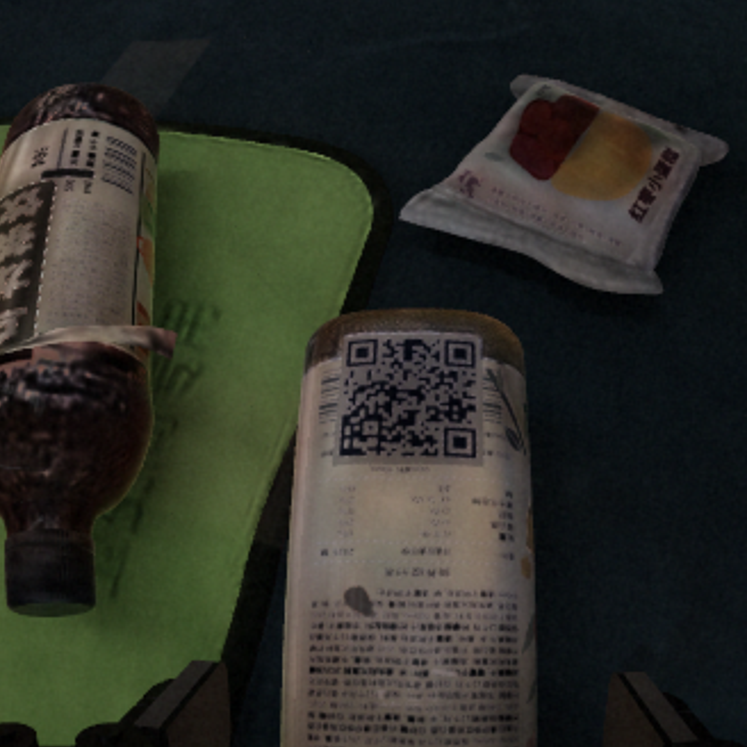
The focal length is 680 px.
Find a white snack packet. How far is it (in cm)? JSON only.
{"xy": [600, 210], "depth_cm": 22.2}
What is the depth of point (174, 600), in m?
0.202
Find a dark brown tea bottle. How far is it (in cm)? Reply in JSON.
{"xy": [42, 367], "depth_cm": 16.1}
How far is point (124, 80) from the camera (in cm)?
29.2
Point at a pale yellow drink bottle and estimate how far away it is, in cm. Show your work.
Location: (395, 588)
Edges: (287, 570), (534, 577)
Span in pixels = √((534 - 287)² + (577 - 570)²) = 247 px
True span ≈ 5.8 cm
Distance = focal length · true span / span in pixels = 680 · 5.8 / 247 = 16.0 cm
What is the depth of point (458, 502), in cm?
15.2
